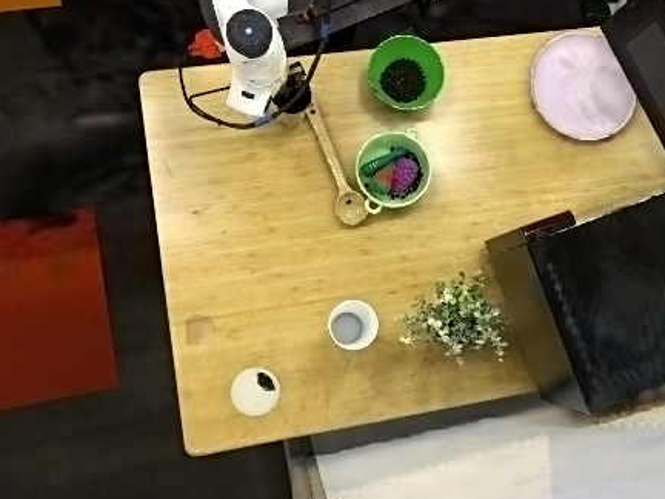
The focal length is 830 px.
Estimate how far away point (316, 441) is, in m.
1.890
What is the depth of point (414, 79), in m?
1.759
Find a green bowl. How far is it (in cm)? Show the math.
Pixel: (404, 45)
Edge pixels: (367, 72), (444, 72)
Size in the image = 444 - 367 = 77 px
True size ~ 15.8 cm
Depth = focal length * true size / size in the image = 830 * 15.8 / 77 = 170.3 cm
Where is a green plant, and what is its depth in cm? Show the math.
Pixel: (462, 313)
Edge pixels: (400, 340), (498, 313)
Size in the image = sqrt((498 - 400)**2 + (340 - 313)**2) = 102 px
True size ~ 18.8 cm
Depth = focal length * true size / size in the image = 830 * 18.8 / 102 = 153.0 cm
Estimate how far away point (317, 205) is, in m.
1.696
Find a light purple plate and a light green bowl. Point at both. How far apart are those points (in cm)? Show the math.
Light purple plate: pixel (570, 66), depth ~ 184.5 cm
Light green bowl: pixel (408, 142), depth ~ 172.3 cm
Offset across the image ~ 39.6 cm
Depth offset = 184.5 - 172.3 = 12.2 cm
Total distance = sqrt(offset across the image**2 + depth offset**2) = sqrt(39.6**2 + 12.2**2) = 41.4 cm
